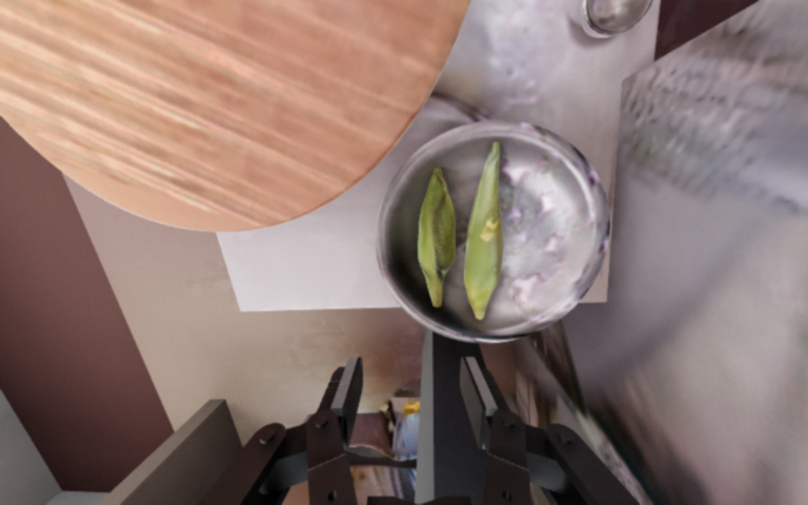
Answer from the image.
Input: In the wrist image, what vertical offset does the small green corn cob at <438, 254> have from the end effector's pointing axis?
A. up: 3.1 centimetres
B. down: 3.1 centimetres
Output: A
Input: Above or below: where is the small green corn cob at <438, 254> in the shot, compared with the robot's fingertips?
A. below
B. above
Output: B
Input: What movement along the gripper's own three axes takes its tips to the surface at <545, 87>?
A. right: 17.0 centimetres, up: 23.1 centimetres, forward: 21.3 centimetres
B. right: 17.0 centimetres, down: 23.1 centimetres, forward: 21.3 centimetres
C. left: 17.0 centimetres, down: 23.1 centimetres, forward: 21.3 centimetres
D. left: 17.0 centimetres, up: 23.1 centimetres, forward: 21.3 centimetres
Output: A
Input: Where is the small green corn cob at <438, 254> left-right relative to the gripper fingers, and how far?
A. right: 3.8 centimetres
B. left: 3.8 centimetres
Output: A
